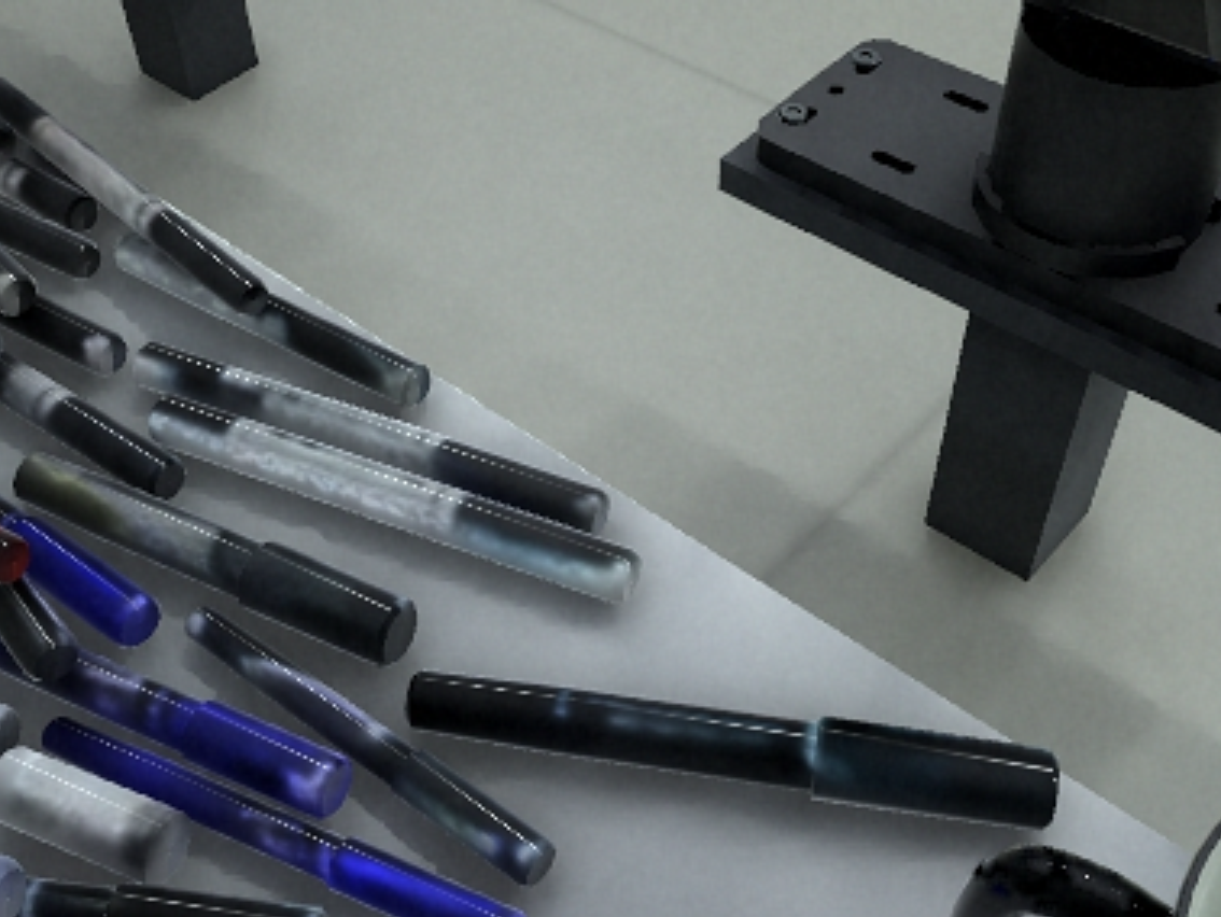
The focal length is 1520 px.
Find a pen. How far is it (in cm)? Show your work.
Position in the image: (880, 760)
Opposite edges: (407, 698), (1058, 791)
Size in pixels = √((1058 - 407)² + (791 - 698)²) = 658 px
Actual size ≈ 13.8 cm
Depth = focal length × actual size / size in pixels = 1520 × 13.8 / 658 = 31.9 cm
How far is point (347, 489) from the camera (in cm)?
38.0
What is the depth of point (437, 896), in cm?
30.6
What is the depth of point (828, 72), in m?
0.490
